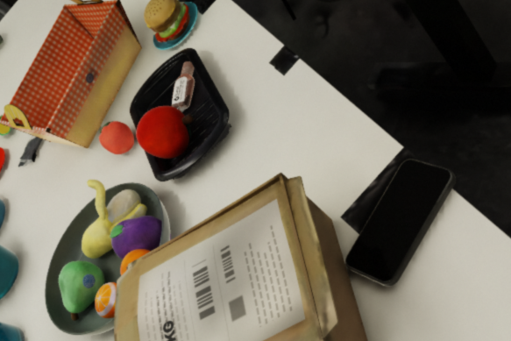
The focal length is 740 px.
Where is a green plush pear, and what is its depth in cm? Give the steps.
Location: (80, 293)
Edges: (63, 302), (95, 265)
Size in pixels = √((95 − 63)² + (302 − 265)²) = 49 px
Real size ≈ 7.2 cm
Distance = focal length × real size / size in pixels = 740 × 7.2 / 49 = 108.7 cm
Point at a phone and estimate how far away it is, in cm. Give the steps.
Location: (420, 188)
Edges: (367, 277), (433, 164)
Size in pixels = √((433 − 367)² + (277 − 164)²) = 131 px
Real size ≈ 15.0 cm
Distance = focal length × real size / size in pixels = 740 × 15.0 / 131 = 84.7 cm
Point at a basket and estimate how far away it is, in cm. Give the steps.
Location: (102, 35)
Edges: (40, 138), (114, 0)
Size in pixels = √((114 − 40)² + (138 − 0)²) = 157 px
Real size ≈ 27.8 cm
Distance = focal length × real size / size in pixels = 740 × 27.8 / 157 = 131.0 cm
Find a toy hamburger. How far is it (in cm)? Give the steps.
Location: (157, 17)
Edges: (150, 28), (184, 4)
Size in pixels = √((184 − 150)² + (28 − 4)²) = 42 px
Real size ≈ 7.4 cm
Distance = focal length × real size / size in pixels = 740 × 7.4 / 42 = 130.4 cm
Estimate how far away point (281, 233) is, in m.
0.796
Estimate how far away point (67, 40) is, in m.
1.410
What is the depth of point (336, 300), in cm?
78.5
